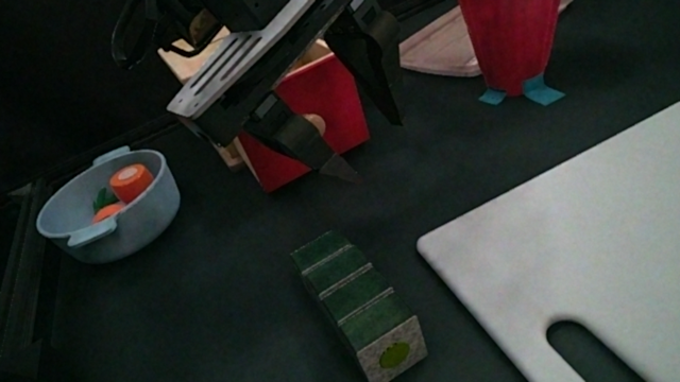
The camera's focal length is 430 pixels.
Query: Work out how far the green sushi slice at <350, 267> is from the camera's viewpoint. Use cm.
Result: The camera is 25.5 centimetres from the green sushi slice at <350, 267>.
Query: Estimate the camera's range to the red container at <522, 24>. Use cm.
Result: Looks like 36.2 centimetres.
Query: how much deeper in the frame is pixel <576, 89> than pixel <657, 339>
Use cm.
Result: About 19.2 centimetres.
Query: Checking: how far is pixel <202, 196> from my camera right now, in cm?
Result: About 43.7 centimetres from the camera.
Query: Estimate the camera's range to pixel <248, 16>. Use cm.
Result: About 22.4 centimetres from the camera.
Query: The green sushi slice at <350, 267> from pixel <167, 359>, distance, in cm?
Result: 14.3 centimetres or so.
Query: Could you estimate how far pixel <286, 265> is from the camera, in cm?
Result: Estimated at 32.7 centimetres.
